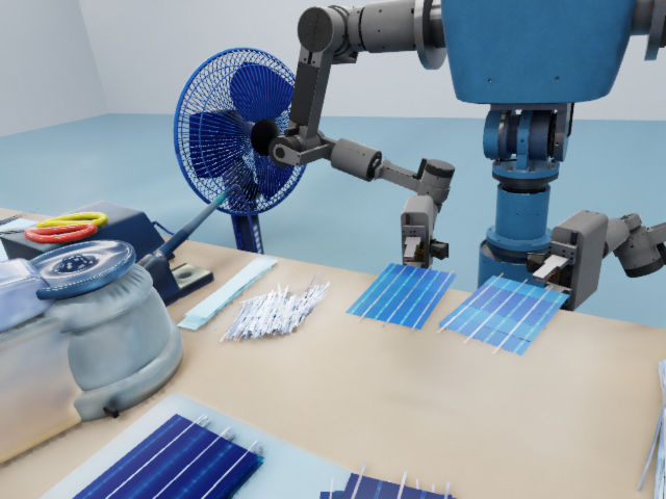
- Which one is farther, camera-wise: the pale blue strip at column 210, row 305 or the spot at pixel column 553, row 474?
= pale blue strip at column 210, row 305
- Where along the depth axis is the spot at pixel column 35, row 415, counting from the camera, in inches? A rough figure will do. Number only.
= 19
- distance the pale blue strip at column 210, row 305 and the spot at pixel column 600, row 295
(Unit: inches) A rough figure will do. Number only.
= 72
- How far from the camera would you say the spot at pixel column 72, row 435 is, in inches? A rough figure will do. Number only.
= 20
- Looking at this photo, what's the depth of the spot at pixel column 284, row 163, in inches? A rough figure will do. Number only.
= 41
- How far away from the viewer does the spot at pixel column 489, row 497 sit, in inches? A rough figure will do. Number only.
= 16
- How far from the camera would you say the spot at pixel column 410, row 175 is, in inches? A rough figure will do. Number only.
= 40
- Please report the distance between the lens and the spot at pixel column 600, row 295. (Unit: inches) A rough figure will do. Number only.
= 79
